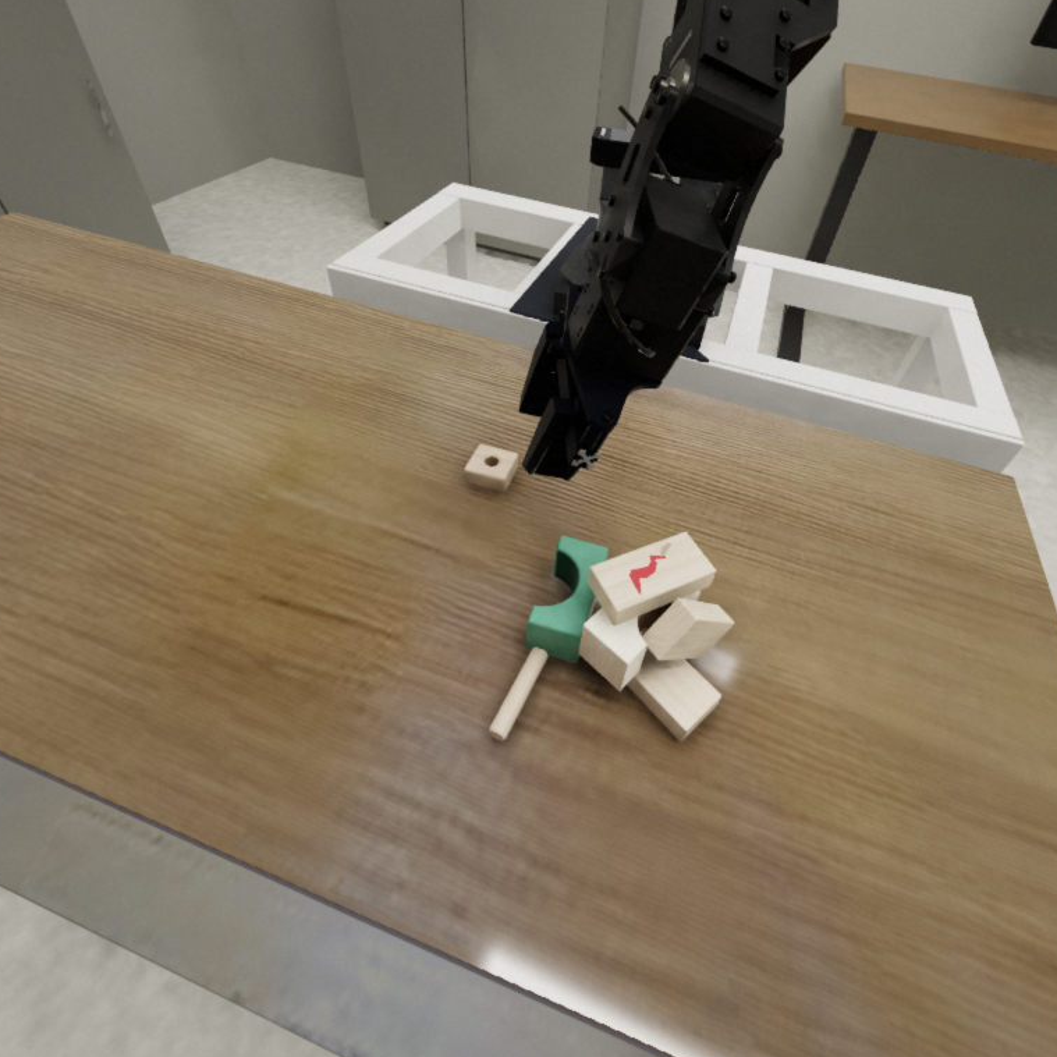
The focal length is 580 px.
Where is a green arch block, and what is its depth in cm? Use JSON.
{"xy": [552, 624], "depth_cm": 28.9}
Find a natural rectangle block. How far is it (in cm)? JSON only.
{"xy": [678, 559], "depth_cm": 29.0}
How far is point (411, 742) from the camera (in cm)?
27.1
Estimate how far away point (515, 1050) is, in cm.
19.9
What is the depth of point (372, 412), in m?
0.433
